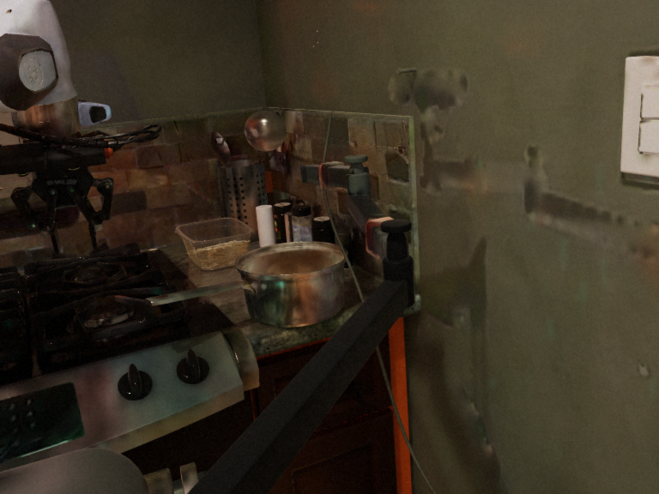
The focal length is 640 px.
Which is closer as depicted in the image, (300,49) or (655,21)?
(655,21)

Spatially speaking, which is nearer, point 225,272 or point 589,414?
point 589,414

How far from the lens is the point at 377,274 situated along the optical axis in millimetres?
1188

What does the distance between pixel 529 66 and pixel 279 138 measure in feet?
2.252

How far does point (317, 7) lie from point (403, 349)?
66.7 cm

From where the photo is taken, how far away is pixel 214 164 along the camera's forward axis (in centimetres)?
152.3

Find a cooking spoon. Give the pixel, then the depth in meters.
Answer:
[221, 154], 1.448 meters

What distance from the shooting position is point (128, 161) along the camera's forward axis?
4.705 ft

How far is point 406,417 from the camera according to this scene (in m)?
1.179

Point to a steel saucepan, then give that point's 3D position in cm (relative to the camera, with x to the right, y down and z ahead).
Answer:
[300,277], at (-4.2, 4.5, 93.9)

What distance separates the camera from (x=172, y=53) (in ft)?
4.717

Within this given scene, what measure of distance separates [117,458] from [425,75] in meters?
0.684

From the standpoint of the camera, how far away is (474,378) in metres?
0.987

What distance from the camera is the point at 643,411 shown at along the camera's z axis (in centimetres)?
70.7

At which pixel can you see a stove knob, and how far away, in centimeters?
(187,369), 89.9 centimeters

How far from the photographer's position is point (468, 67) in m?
0.860

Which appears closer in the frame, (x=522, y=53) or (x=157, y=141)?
(x=522, y=53)

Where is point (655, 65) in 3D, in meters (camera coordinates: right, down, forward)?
(0.311, -0.173, 0.608)

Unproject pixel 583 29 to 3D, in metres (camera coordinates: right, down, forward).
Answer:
(0.272, -0.233, 0.681)

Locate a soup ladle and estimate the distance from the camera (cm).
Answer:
[262,131], 133.9 cm

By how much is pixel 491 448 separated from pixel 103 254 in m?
0.821
